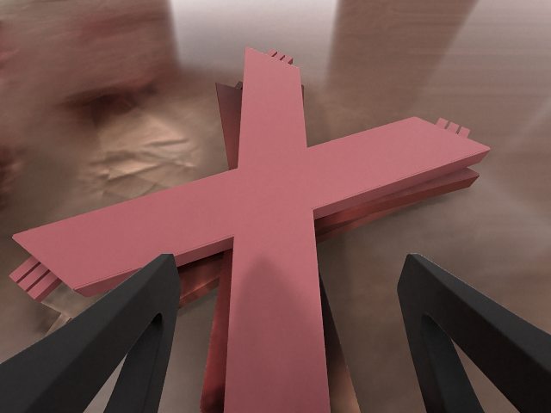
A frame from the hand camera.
[request] Report the point-to-point distance between the spot at <205, 194> and the spot at <129, 261>. Report lengths in cm. Just the number.
[reply] 4.3
[request] Which one is more in the foreground, the spot at <205, 194> or the spot at <452, 317>?
[reply] spot at <452, 317>
[request] Which is farther away in this picture, the spot at <129, 261> or the spot at <281, 54>?
[reply] spot at <281, 54>
[request] So how far away from us is the spot at <207, 395> in this picture in cm? Just the number.
[reply] 11.5
[request] Which object, the spot at <439, 279> or the spot at <304, 154>, has more distance to the camera?
[reply] spot at <304, 154>
